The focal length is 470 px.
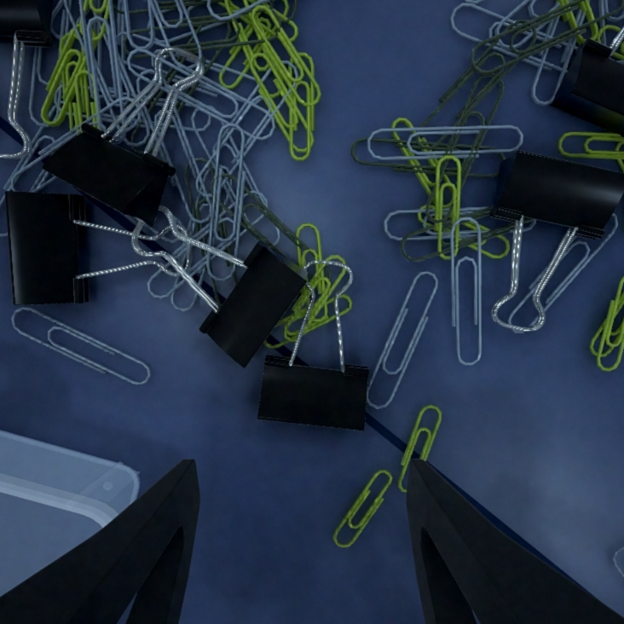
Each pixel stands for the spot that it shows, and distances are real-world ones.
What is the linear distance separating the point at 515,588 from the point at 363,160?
116mm

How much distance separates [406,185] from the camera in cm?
14.4

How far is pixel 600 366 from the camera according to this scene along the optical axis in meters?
0.15

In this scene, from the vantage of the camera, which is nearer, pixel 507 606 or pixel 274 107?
pixel 507 606

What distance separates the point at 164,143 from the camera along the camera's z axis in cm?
14.2

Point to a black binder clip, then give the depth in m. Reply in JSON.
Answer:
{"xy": [306, 398], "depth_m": 0.141}

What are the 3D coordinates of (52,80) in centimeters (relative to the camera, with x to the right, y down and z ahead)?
(-7.6, -6.8, 13.7)

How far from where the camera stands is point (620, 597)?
162 millimetres

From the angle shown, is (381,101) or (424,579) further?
(381,101)

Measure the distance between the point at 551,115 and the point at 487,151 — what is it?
0.02m

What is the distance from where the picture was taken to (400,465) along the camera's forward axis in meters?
0.15

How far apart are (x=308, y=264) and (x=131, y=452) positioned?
85 millimetres

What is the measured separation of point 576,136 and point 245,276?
0.356 ft

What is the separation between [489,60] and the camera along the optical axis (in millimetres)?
139

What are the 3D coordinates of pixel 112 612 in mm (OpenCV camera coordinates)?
(-29, 44, 69)

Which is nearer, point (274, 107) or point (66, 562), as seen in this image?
point (66, 562)

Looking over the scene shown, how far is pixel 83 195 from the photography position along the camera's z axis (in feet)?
0.47

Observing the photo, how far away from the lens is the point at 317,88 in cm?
13.8
